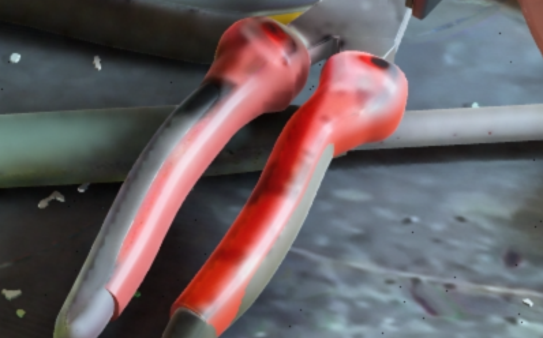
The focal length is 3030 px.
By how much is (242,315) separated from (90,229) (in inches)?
2.25

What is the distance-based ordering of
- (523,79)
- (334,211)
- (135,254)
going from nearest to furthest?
1. (135,254)
2. (334,211)
3. (523,79)

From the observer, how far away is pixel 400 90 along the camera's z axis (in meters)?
0.870

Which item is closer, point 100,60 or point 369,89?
point 369,89

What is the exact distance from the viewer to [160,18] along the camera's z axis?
0.930 meters

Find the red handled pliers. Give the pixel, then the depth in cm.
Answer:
[362,21], 89.2 cm

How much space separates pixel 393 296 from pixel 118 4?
0.470 ft

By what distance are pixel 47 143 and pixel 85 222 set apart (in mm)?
25

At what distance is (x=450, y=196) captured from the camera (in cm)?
89.0

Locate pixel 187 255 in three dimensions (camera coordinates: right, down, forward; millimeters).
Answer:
(-24, 25, 864)

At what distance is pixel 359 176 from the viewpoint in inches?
35.31

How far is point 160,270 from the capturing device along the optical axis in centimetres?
85.8

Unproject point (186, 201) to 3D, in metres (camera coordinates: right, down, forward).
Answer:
(-0.025, 0.009, 0.884)

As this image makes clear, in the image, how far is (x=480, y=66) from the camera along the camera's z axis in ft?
3.100

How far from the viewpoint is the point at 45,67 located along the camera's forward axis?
93.6cm

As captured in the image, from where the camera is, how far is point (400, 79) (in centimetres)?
87.1

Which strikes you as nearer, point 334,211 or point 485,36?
point 334,211
